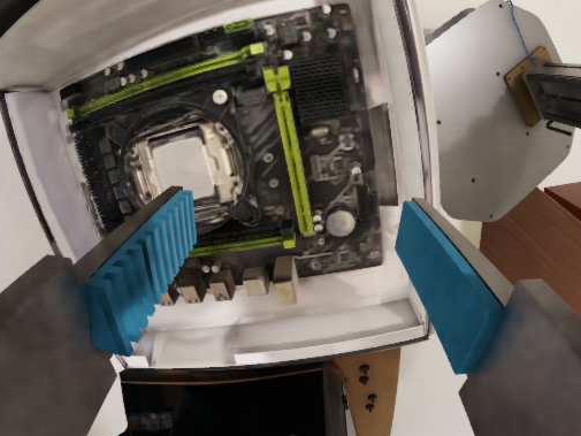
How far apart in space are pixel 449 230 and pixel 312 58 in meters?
0.140

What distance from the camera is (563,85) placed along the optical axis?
493 millimetres

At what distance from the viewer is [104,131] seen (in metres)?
0.192

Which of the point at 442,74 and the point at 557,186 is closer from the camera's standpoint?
the point at 442,74

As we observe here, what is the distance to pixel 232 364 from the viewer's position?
0.731ft

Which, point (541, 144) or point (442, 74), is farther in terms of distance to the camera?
point (541, 144)

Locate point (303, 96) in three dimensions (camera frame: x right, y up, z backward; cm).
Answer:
(0.8, 7.2, -17.4)

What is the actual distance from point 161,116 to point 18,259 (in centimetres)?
15.0

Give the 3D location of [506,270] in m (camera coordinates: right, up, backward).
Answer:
(0.965, -0.233, -1.151)

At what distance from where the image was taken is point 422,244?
6.9cm

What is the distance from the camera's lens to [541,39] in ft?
1.870

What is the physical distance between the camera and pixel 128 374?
342mm

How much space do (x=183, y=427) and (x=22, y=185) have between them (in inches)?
10.09

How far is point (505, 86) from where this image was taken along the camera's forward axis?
2.102ft

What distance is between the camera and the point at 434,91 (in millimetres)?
665

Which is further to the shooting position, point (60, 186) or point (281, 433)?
point (281, 433)

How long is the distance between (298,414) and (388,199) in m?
0.197
